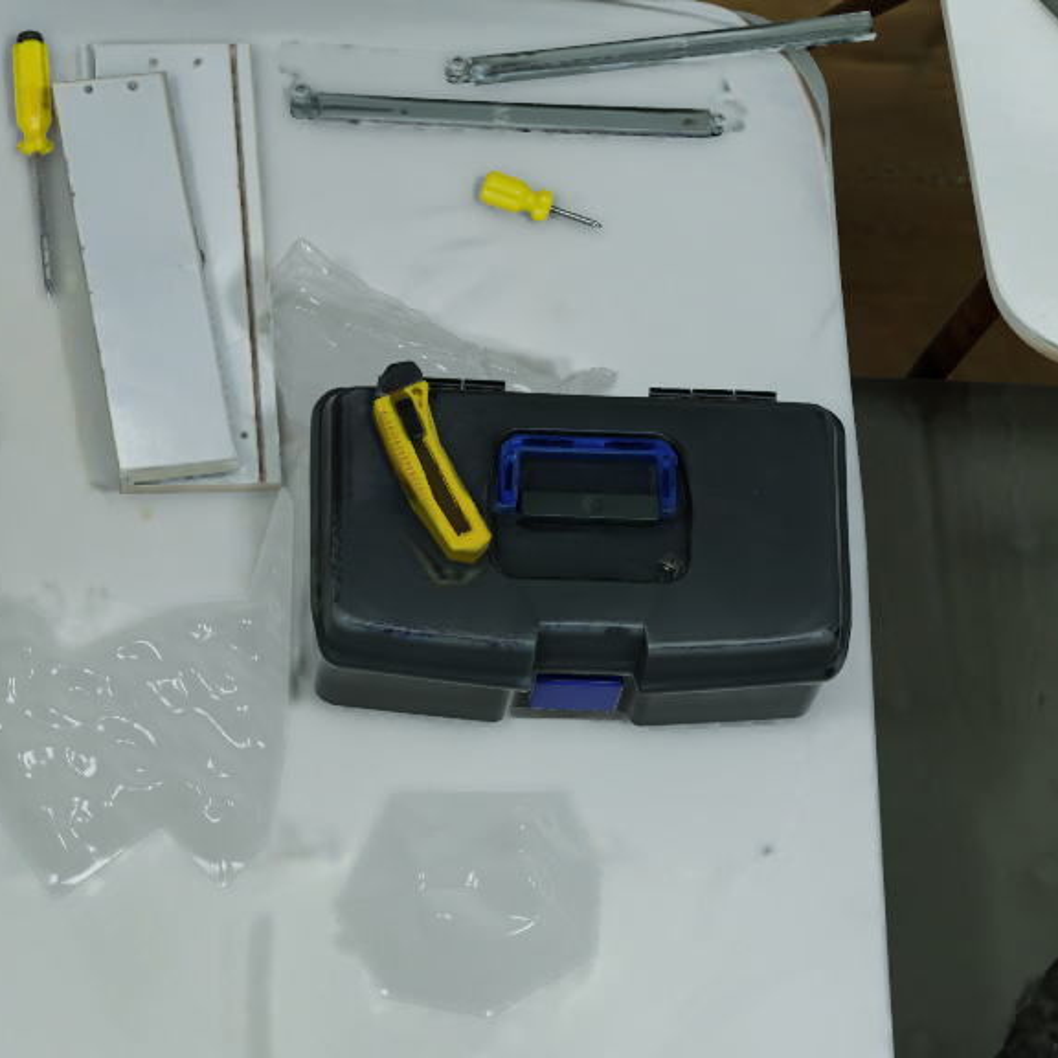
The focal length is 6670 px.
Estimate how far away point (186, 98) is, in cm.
469.7
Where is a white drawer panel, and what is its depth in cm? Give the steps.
Pixel: (118, 112)
Edges: (84, 284), (201, 263)
Span in pixels = √((201 − 84)² + (284 − 263)²) = 119 px
Actual span ≈ 8.3 cm
Depth = focal length × actual span ÷ span in pixels = 6670 × 8.3 ÷ 119 = 465.2 cm
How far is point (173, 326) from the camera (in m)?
4.58
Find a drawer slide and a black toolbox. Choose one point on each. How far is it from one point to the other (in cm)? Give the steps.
Drawer slide: pixel (425, 109), depth ≈ 472.4 cm
Black toolbox: pixel (662, 641), depth ≈ 443.8 cm
Gap across the image ≈ 40.9 cm
Depth gap = 472.4 − 443.8 = 28.6 cm
Total distance = √(gap across the image² + depth gap²) = √(40.9² + 28.6²) = 49.9 cm
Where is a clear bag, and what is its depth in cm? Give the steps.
Pixel: (458, 939)
Edges: (332, 901), (598, 901)
Span in pixels = 598 − 332 = 266 px
Actual span ≈ 18.0 cm
Depth = focal length × actual span ÷ span in pixels = 6670 × 18.0 ÷ 266 = 451.4 cm
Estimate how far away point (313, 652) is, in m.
4.54
